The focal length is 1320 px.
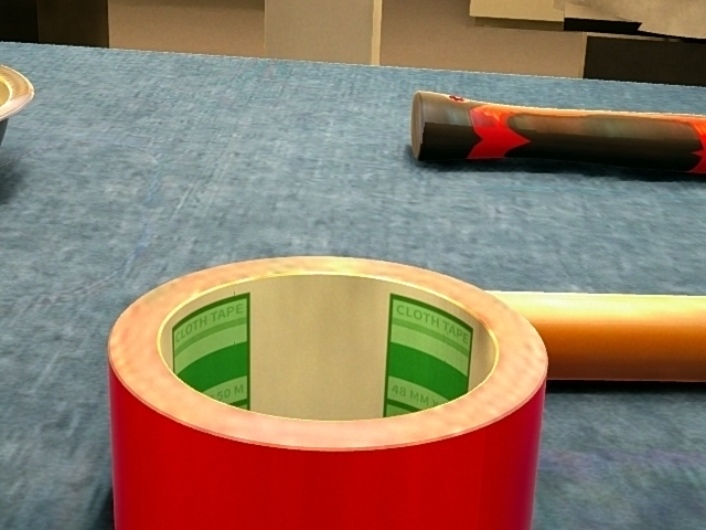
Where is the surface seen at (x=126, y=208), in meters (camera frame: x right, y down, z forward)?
(-0.087, -0.022, 0.508)

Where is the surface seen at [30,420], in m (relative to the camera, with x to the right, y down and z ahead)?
(-0.087, 0.042, 0.357)

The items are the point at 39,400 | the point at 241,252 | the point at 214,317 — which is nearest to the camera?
the point at 214,317

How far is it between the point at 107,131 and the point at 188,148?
4.4 centimetres

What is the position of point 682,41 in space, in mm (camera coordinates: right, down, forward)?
(204, -138, 816)

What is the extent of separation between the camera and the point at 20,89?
0.517 metres

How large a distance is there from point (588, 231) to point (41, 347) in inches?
8.50

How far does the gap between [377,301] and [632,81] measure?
1.739ft

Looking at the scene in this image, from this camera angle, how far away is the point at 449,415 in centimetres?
27.3

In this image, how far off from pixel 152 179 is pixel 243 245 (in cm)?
8.0

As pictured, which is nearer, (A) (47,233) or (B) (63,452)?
(B) (63,452)

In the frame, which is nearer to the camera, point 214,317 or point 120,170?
point 214,317

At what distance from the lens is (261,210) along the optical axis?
0.511 meters

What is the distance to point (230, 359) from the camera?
339 millimetres

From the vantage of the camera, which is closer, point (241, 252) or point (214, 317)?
point (214, 317)

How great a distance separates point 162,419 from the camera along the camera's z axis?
27.1cm

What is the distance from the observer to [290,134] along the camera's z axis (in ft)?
1.980

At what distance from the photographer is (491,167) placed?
0.570 m

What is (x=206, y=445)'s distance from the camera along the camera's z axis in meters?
0.265

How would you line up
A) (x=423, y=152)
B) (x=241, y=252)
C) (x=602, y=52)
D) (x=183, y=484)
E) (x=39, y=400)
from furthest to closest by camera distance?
(x=602, y=52)
(x=423, y=152)
(x=241, y=252)
(x=39, y=400)
(x=183, y=484)

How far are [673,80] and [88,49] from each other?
35.9 cm

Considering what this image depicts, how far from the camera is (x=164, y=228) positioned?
19.31 inches

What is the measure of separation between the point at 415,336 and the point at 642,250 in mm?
176
